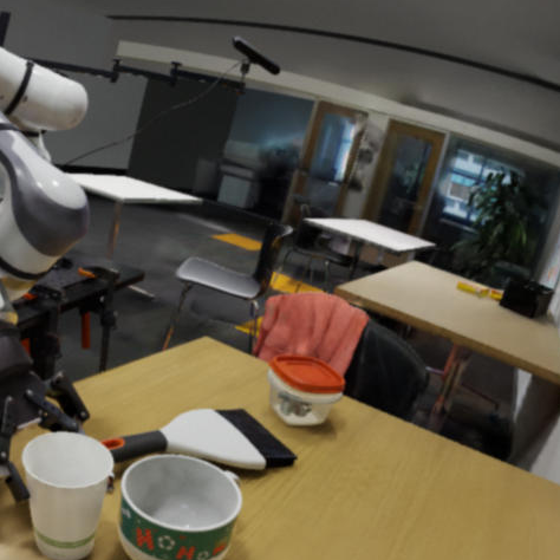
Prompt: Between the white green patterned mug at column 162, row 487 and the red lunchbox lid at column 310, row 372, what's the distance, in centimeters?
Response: approx. 38.7 cm

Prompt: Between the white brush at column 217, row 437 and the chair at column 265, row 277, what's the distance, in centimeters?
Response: approx. 176.5 cm

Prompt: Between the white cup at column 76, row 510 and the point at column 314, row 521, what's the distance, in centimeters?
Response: approx. 31.1 cm

